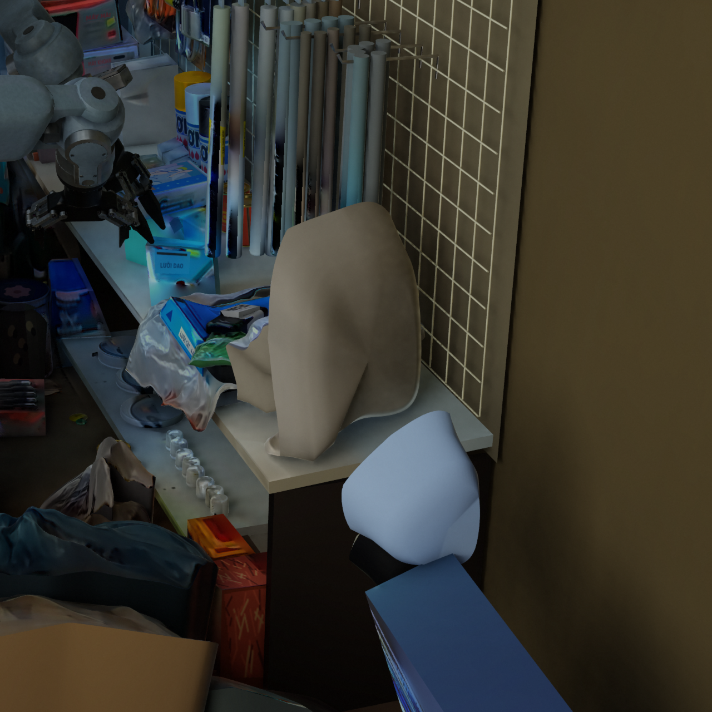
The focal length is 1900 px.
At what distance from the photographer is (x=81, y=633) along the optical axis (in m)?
1.991

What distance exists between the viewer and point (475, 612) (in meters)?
1.993

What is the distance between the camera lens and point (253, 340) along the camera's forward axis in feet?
7.872

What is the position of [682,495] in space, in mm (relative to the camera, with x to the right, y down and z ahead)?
(351, 150, 2041)

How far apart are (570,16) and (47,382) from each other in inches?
60.95

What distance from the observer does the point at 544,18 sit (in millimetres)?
2200

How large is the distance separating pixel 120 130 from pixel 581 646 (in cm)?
85.4

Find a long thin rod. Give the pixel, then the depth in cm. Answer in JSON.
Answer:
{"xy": [329, 139], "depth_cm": 253.6}

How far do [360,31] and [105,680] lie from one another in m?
0.947

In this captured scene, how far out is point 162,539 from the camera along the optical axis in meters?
2.396

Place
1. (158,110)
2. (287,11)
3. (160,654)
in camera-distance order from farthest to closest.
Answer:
(158,110) → (287,11) → (160,654)

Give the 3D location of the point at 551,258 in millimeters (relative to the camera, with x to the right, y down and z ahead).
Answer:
(233, -116, 2255)

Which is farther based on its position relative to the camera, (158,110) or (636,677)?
(158,110)

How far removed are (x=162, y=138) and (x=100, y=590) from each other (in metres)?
1.375

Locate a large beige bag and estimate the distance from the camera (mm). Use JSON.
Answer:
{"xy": [318, 328], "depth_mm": 2292}

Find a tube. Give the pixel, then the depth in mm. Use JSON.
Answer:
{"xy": [258, 228], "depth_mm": 2715}

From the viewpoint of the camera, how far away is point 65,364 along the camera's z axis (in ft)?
11.365

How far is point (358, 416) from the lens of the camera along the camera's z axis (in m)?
2.416

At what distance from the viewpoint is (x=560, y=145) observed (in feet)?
7.216
